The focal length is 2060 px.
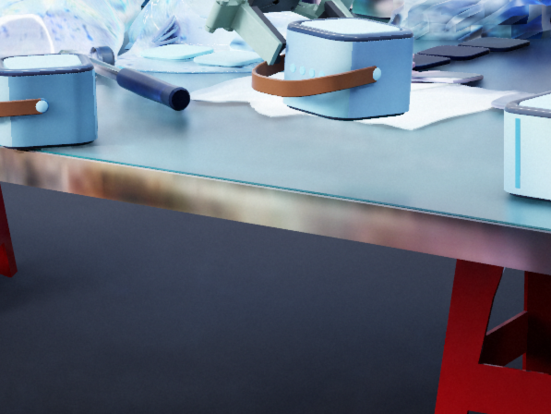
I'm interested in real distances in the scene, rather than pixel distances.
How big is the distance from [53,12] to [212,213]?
0.626m

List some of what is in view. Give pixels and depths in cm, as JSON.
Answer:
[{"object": "blue box", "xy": [380, 81], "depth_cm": 165.1}, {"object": "dark cap", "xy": [449, 53], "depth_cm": 218.9}, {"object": "hammer", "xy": [140, 79], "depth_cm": 198.6}]

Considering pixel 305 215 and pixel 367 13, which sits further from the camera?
pixel 367 13

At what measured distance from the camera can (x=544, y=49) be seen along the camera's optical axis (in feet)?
7.312

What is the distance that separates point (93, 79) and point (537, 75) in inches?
20.16

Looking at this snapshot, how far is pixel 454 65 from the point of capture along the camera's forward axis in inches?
84.45

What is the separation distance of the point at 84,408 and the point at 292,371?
389 mm

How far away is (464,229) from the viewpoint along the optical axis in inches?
59.14

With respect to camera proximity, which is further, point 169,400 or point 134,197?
point 169,400

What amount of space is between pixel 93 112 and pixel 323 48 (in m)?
0.249

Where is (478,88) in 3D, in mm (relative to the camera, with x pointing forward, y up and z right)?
(1992, 115, 196)

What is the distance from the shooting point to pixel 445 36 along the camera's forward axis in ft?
7.566

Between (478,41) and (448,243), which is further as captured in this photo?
(478,41)

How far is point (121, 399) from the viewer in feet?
11.362

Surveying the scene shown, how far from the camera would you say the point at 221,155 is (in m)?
1.733

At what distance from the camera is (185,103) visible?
193.1 centimetres

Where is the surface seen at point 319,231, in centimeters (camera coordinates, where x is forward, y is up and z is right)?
(159.0, -1.9, 3.4)

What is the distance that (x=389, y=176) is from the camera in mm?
1640
